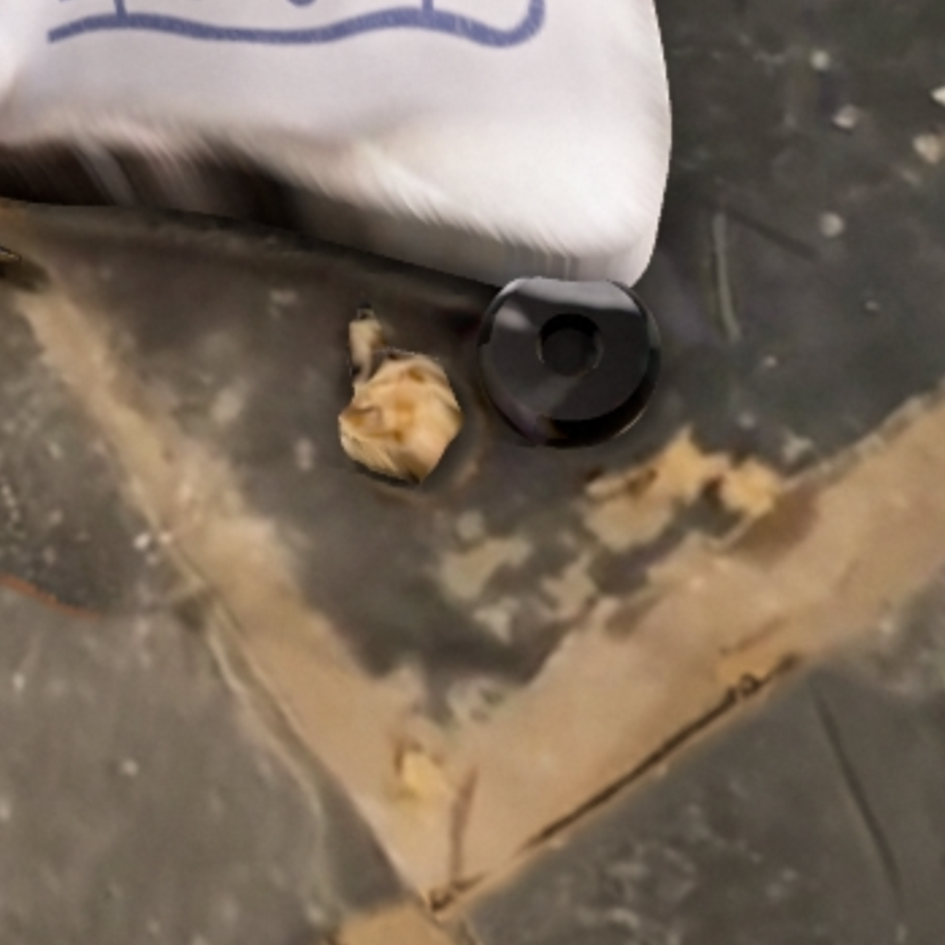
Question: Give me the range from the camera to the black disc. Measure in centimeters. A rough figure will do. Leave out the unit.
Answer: 49

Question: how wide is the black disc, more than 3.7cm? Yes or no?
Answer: Yes

